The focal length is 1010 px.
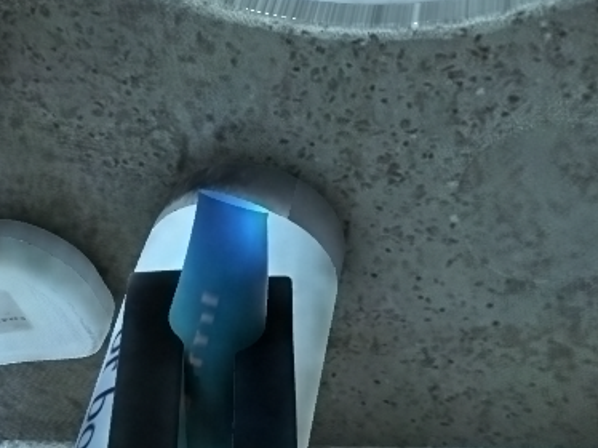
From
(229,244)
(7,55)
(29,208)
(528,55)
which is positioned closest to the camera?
(229,244)

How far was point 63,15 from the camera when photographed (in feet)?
1.13

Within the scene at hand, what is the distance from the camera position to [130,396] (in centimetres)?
11.2

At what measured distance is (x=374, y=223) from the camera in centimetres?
38.7

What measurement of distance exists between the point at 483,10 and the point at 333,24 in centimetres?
4.8

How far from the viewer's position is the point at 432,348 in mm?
431

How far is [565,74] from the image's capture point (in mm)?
329

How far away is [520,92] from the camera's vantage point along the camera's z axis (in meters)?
0.34

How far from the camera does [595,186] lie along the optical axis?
1.176 feet

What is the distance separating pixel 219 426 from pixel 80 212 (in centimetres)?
29.8

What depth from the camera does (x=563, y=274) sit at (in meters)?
0.39

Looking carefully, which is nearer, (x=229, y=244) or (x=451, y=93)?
(x=229, y=244)

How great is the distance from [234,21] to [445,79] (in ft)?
0.24

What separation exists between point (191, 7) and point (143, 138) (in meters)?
0.06

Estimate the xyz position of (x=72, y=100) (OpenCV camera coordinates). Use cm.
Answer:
(-8.4, -4.6, 37.0)

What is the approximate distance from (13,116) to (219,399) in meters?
0.28

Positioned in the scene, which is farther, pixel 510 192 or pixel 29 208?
pixel 29 208

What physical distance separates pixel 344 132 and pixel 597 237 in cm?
10.0

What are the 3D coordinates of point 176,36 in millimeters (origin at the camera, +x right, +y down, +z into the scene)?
(-42, -64, 343)

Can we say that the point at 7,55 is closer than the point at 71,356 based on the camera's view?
Yes

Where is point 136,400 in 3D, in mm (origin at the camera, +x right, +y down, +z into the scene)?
(-18, 20, 112)

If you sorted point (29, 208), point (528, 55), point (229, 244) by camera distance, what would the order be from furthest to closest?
point (29, 208) → point (528, 55) → point (229, 244)

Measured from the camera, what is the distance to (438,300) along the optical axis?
0.41 metres
